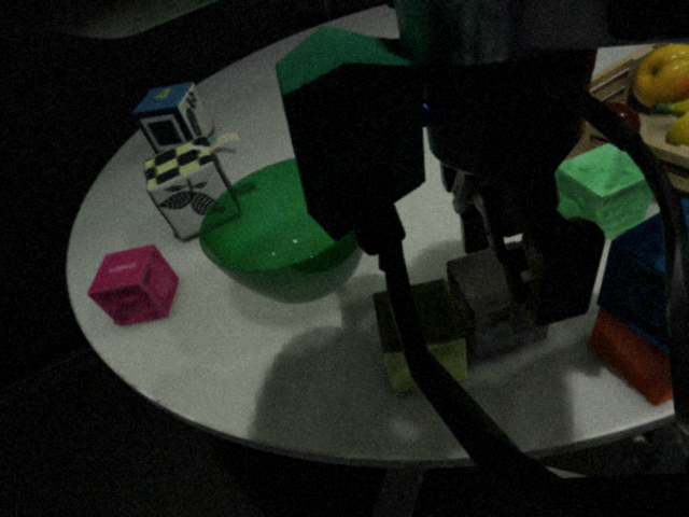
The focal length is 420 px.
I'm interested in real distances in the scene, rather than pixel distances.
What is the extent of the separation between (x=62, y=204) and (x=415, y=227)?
107.8cm

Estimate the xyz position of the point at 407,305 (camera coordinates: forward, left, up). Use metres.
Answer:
(0.100, -0.015, -0.011)

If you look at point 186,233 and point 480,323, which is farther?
point 186,233

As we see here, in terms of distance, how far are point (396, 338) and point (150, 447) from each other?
3.734 ft

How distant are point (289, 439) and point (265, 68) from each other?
0.776 meters

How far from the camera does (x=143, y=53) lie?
1.000m

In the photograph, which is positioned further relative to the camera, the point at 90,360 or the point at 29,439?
the point at 90,360

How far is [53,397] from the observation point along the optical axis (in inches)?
53.53

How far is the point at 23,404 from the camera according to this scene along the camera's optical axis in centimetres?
137.0

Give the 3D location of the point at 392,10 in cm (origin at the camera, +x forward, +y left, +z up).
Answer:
(93.7, -10.6, 54.8)

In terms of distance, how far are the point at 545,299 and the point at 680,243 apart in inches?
3.67

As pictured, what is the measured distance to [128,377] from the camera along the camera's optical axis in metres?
0.383

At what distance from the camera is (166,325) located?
41.7 cm

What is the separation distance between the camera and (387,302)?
0.306 meters

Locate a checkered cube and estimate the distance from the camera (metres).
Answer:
(174, 182), 0.459 metres

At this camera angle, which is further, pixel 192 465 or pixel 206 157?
pixel 192 465

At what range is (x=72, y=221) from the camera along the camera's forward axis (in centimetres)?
116.1

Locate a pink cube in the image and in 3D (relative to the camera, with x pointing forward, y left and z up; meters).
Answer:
(142, 289), at (0.393, 0.187, -0.028)

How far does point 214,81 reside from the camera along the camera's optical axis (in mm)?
887
